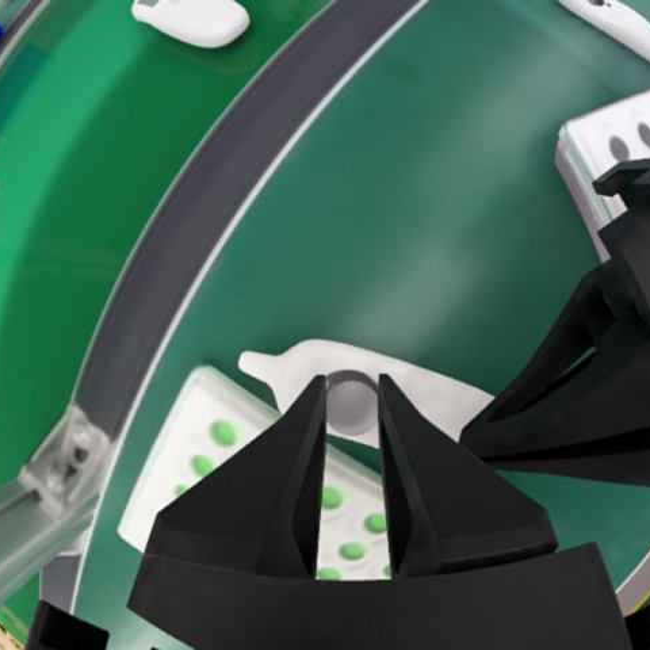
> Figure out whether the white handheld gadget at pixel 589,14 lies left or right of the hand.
Right
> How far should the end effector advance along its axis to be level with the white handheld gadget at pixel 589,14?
11.8 cm
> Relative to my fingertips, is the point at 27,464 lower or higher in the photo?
Lower
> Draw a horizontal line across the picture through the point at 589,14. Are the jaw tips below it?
Yes
